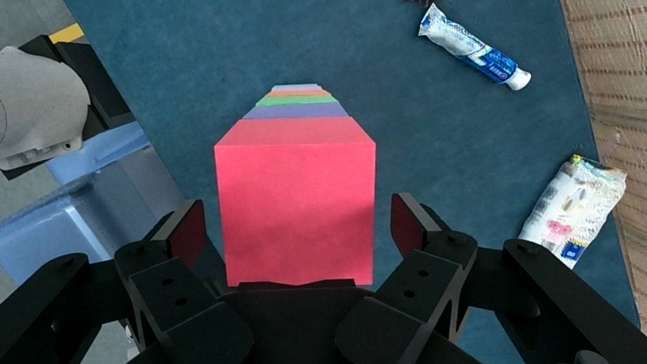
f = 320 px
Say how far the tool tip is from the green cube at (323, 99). 16.3 cm
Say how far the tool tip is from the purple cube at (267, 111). 10.5 cm
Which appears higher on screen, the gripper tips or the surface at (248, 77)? the surface at (248, 77)
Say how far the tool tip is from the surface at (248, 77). 41.7 cm
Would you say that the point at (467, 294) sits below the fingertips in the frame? yes
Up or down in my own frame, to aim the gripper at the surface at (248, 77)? up
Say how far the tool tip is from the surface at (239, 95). 41.8 cm
